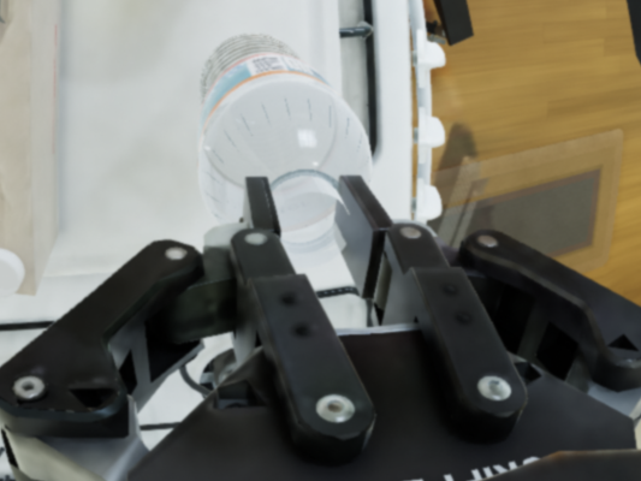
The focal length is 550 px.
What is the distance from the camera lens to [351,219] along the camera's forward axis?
158 mm

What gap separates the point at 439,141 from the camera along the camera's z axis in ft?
1.554

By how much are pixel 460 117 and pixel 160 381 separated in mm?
1465

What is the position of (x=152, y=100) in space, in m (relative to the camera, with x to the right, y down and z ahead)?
(-0.105, -0.088, 0.330)

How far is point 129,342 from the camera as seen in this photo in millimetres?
98

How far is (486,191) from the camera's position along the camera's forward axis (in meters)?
1.595

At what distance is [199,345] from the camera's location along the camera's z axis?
0.411ft

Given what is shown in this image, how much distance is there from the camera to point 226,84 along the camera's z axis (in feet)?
0.673

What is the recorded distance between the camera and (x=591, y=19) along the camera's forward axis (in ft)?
4.731

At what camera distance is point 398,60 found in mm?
398

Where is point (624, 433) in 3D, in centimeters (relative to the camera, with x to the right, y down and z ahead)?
(5.3, 3.3, 8.2)

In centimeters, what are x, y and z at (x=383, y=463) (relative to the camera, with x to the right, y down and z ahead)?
(1.0, 3.2, 7.6)

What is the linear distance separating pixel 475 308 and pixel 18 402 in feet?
0.262

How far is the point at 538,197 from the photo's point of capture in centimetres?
165.9

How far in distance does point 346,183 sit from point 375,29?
10.26 inches

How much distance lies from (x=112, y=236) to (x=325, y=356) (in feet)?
1.038
